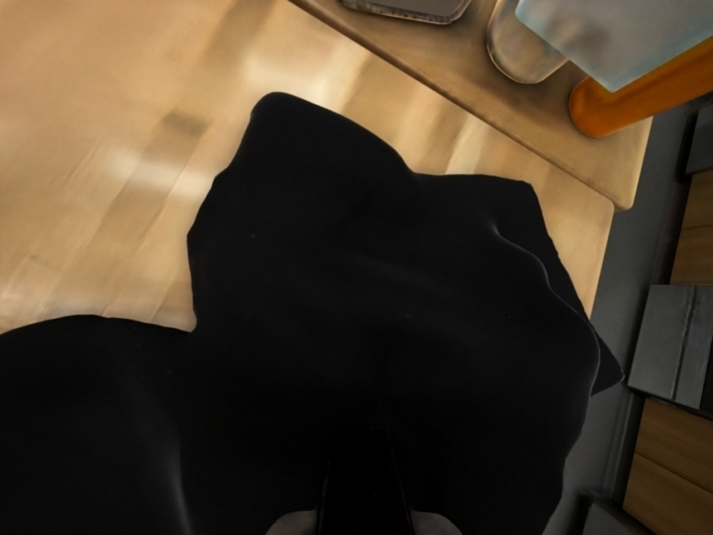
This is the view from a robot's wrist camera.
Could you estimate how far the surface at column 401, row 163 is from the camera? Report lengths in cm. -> That's 13.6 cm.
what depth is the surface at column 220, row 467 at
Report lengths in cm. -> About 8.2 cm from the camera.
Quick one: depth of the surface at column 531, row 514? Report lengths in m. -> About 0.074 m.
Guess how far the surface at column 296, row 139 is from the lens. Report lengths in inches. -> Roughly 4.5 in from the viewpoint.
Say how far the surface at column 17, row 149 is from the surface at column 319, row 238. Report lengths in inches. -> Best guess: 7.9 in.
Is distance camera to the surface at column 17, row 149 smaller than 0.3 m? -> yes
